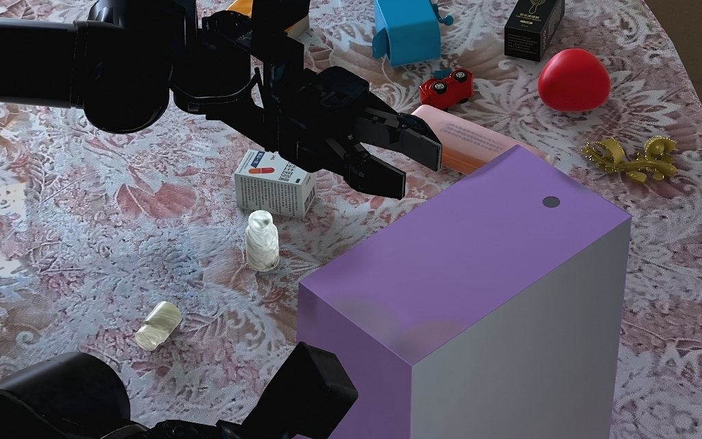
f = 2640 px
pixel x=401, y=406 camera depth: 6.4 feet
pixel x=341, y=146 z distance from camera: 7.4 feet
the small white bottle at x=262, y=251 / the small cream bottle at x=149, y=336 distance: 0.5 feet
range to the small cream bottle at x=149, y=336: 7.7 feet
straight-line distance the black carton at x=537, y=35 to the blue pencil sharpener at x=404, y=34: 0.4 feet
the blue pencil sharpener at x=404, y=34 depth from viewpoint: 8.6 feet
